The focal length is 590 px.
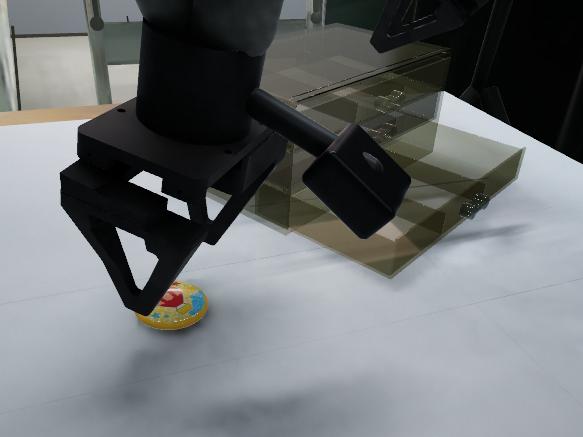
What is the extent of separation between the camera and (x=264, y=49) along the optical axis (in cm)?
25.9

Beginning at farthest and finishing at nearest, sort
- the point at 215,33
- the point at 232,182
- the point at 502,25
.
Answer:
the point at 502,25 > the point at 232,182 > the point at 215,33

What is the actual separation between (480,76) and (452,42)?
0.467 metres

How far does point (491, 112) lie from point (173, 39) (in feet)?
4.959

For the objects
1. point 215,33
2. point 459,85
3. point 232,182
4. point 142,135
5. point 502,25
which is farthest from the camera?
point 459,85

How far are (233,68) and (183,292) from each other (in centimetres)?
15.9

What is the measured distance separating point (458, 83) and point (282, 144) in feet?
5.925

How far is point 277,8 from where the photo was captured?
23.8 centimetres

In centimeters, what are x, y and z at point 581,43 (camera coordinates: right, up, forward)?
(83.6, 50.4, 169.9)

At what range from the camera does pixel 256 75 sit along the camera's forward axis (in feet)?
0.878

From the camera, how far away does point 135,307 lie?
12.24 inches

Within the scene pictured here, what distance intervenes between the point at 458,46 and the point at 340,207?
6.155 feet

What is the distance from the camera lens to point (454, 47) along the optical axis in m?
1.978

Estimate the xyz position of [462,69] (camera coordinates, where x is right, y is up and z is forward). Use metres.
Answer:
(0.572, 0.499, 1.973)

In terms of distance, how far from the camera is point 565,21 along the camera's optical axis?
5.653ft

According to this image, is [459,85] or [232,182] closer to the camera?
[232,182]

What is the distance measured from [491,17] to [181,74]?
1272 millimetres

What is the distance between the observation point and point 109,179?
0.878 feet

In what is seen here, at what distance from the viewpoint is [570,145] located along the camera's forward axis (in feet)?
5.519

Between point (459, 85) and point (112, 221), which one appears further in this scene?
point (459, 85)

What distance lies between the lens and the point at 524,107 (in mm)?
1883

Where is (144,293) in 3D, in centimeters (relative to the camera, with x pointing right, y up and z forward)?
(-7.5, -3.8, 29.9)

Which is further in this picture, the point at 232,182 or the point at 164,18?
the point at 232,182
